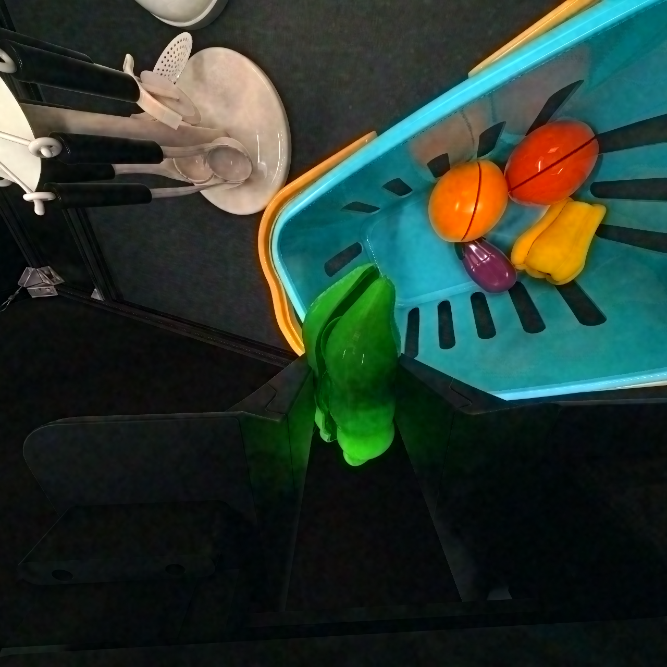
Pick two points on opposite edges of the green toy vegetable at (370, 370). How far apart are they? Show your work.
Actual span ≈ 2.1 cm
Endpoints: (326, 370), (396, 370)
Apparent span = 396 − 326 = 70 px
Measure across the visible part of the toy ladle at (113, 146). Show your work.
Actual span ≈ 16.3 cm
Endpoints: (35, 139), (252, 161)
Apparent span = √((252 − 35)² + (161 − 139)²) = 218 px
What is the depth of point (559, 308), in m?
0.207
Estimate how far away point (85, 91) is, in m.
0.145
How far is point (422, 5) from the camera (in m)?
0.192
